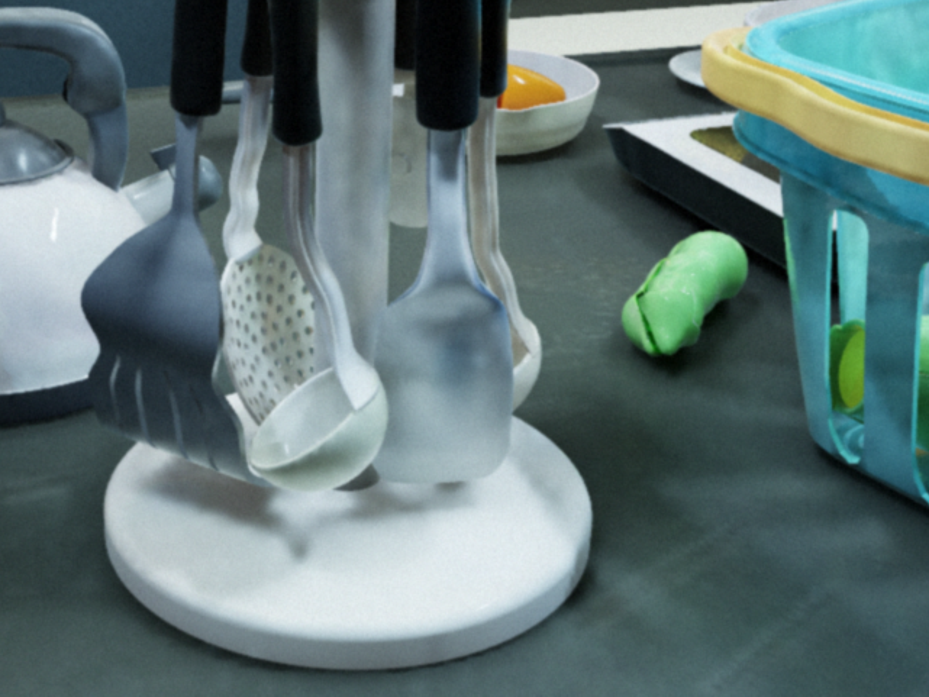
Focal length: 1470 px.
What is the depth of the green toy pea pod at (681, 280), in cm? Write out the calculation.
Actual size ≈ 2.4 cm
Endpoints: (662, 264), (713, 307)
Size in the image = sqrt((713 - 662)^2 + (307 - 264)^2) = 67 px
Depth = focal length * actual size / size in the image = 1470 * 2.4 / 67 = 52.7 cm
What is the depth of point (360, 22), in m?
0.361
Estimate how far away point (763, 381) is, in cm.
51.0
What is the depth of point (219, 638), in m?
0.371
